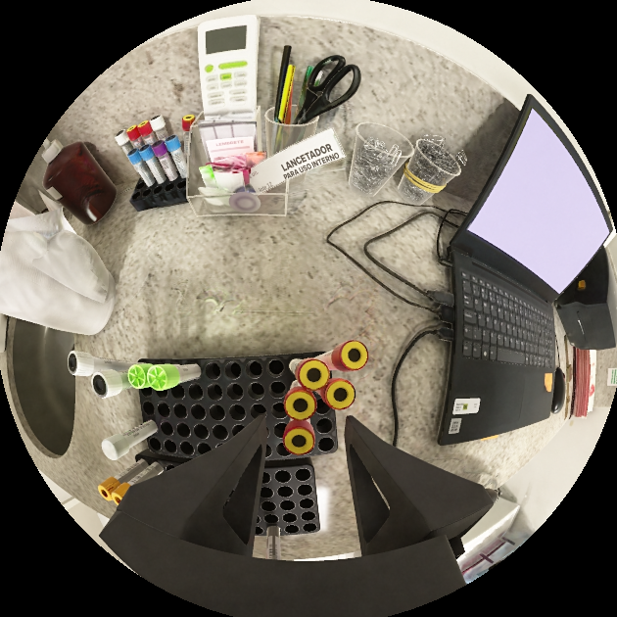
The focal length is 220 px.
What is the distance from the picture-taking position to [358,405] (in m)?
0.195

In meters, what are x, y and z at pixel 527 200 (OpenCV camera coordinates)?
(0.279, -0.140, 0.151)

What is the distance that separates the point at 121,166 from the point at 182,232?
0.606 feet

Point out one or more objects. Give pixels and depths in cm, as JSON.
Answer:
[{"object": "black laptop", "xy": [521, 253], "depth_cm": 21.1}, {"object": "red capped tube", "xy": [313, 376], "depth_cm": 9.5}]

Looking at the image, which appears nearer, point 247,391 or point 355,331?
point 247,391

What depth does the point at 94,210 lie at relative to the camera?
0.180 metres

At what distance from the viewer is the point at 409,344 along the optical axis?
0.215 metres

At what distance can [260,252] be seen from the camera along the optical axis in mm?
219

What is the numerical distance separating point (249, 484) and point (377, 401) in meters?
0.162

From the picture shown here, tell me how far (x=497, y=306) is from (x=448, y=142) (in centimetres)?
23.6

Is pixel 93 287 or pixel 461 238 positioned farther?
pixel 461 238

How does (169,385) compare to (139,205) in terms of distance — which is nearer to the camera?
(169,385)

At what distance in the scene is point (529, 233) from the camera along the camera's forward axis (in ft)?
0.600

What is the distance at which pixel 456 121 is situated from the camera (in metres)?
0.151

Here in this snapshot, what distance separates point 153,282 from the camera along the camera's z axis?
197 millimetres

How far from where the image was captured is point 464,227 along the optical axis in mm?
213

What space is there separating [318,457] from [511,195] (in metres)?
0.373

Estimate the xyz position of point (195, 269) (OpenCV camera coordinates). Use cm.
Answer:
(-11.9, -4.1, 20.6)
